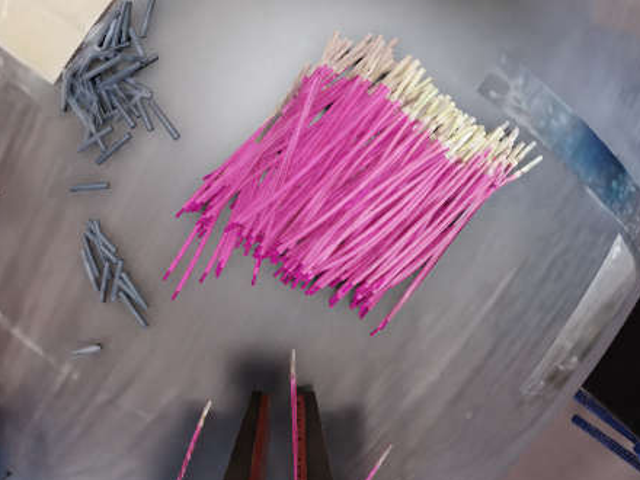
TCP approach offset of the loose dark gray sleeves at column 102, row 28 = 0.8 cm
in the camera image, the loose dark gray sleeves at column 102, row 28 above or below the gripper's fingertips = above
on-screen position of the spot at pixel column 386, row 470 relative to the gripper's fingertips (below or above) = below
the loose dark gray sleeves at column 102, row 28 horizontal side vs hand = left
